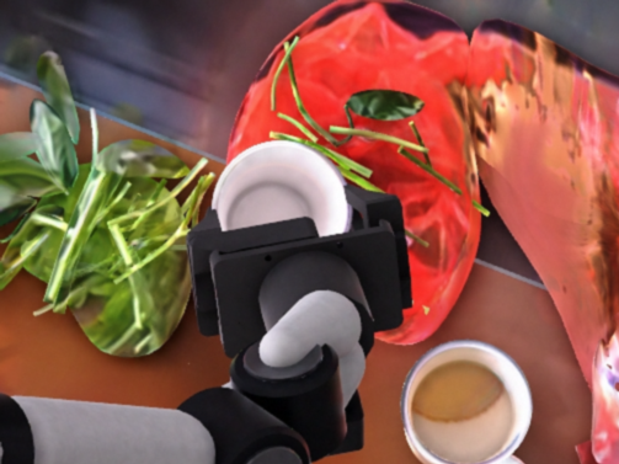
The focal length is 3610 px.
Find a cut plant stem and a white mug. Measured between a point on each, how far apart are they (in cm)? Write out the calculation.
Cut plant stem: pixel (417, 148), depth ≈ 219.4 cm
White mug: pixel (448, 425), depth ≈ 218.7 cm
Difference in the image plane ≈ 16.9 cm
Depth difference = 219.4 − 218.7 = 0.7 cm
Straight-line distance = √(difference in the image plane² + depth difference²) = √(16.9² + 0.7²) = 16.9 cm
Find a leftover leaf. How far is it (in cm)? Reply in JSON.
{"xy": [384, 104], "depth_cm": 221.0}
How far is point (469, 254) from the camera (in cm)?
222.8
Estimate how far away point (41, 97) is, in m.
2.22
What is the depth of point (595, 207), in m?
2.24
